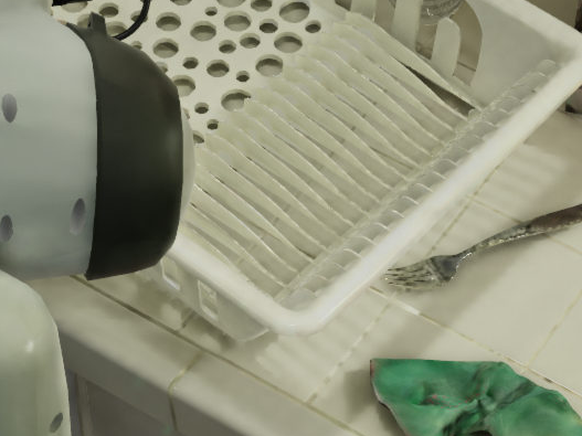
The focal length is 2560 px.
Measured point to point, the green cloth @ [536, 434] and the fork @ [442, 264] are 0.19 m apart.
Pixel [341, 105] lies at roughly 1.93 m from the camera.
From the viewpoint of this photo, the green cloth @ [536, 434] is 1.73 m away.
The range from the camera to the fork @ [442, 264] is 1.87 m.
